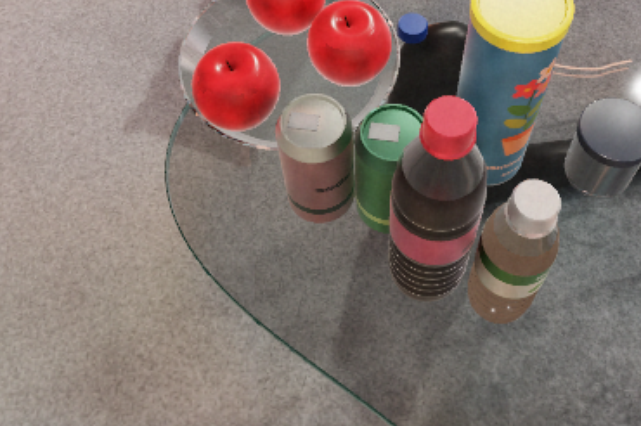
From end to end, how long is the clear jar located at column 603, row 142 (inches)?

3.5 in

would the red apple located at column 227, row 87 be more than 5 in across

no

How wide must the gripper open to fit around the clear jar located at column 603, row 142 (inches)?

2.2 in

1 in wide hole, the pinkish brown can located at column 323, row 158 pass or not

no

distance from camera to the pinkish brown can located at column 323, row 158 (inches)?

21.6 in

